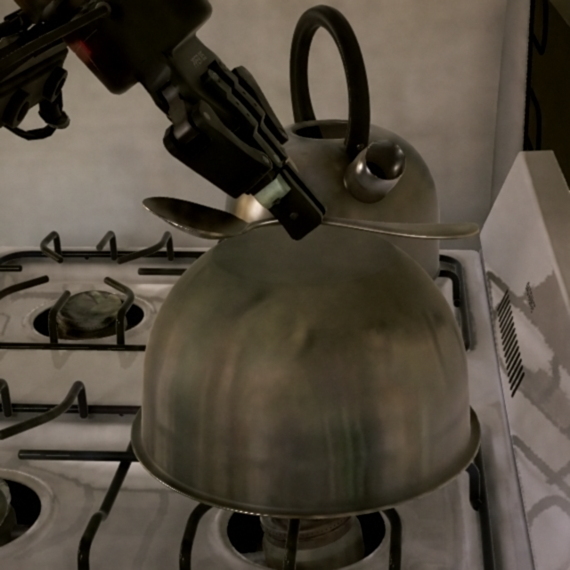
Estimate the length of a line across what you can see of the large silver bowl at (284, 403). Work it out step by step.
Actual span ~ 18.7 cm
Opposite edges: (142, 371), (468, 371)
Span in pixels = 468 - 142 = 326 px
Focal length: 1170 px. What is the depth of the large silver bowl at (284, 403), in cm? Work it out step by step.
Depth = focal length * actual span / span in pixels = 1170 * 18.7 / 326 = 67.1 cm
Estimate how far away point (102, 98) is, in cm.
122.9
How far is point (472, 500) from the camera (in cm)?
73.0
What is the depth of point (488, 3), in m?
1.153
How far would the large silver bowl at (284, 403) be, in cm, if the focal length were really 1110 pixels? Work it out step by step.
Depth = focal length * actual span / span in pixels = 1110 * 18.7 / 326 = 63.7 cm
